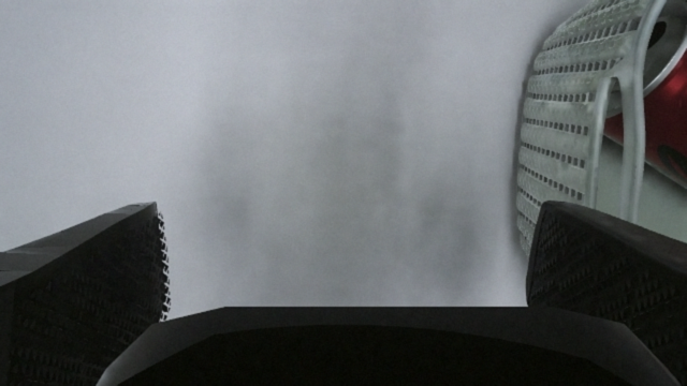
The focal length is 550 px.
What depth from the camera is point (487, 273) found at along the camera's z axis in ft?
0.882

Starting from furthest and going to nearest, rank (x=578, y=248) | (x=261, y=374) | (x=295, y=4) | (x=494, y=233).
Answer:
(x=494, y=233) → (x=295, y=4) → (x=578, y=248) → (x=261, y=374)

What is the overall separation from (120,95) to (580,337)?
239 mm

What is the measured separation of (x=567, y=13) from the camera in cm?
24.8

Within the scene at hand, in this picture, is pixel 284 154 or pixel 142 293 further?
pixel 284 154

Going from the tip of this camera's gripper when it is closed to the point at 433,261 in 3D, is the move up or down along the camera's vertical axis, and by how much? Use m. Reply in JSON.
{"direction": "down", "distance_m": 0.022}

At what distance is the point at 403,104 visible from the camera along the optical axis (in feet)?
0.809

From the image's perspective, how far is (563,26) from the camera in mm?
228

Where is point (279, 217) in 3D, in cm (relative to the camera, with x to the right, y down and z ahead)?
(-2.9, 1.1, 24.9)

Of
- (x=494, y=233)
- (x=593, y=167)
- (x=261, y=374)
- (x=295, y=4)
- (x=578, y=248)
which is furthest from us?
(x=494, y=233)

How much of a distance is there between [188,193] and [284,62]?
70 millimetres

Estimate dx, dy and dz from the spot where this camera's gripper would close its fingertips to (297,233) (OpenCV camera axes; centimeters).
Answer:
(-2.2, 0.8, 13.9)

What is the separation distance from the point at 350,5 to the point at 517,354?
0.232 metres

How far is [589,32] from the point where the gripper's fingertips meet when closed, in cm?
13.2

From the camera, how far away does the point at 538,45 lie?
0.249 meters

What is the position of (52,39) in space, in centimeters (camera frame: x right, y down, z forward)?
(-11.7, -6.2, 22.2)

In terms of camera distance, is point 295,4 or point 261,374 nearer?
point 261,374

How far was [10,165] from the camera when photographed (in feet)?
0.753

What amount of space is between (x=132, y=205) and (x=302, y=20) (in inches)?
5.85

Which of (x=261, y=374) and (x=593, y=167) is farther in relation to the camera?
(x=593, y=167)

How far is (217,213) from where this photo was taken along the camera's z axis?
245mm

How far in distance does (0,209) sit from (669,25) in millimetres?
280

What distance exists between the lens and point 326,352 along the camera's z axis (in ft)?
0.065

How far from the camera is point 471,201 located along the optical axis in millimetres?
260

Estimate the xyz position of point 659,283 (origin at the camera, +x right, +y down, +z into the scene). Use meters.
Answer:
(0.039, 0.011, 0.069)

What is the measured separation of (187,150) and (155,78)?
3.2 centimetres

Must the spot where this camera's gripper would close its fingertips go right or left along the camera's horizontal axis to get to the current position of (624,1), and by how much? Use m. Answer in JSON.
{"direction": "right", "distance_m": 0.086}
